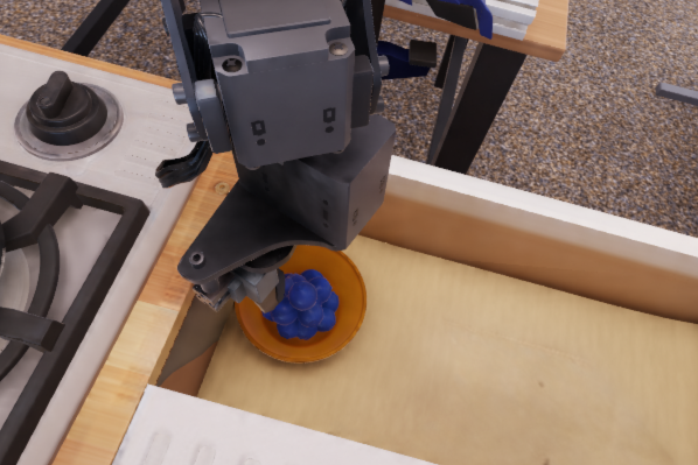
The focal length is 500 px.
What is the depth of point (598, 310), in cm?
34.5
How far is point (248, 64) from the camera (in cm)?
9.6
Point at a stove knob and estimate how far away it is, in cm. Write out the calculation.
Position in the image: (57, 100)
Endpoints: (40, 139), (89, 87)
Span in pixels = sqrt((89 - 40)**2 + (139 - 87)**2) = 71 px
Physical span ~ 3.5 cm
Distance from the camera = focal length * physical span / span in pixels = 500 * 3.5 / 71 = 24.6 cm
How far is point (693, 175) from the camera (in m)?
1.007
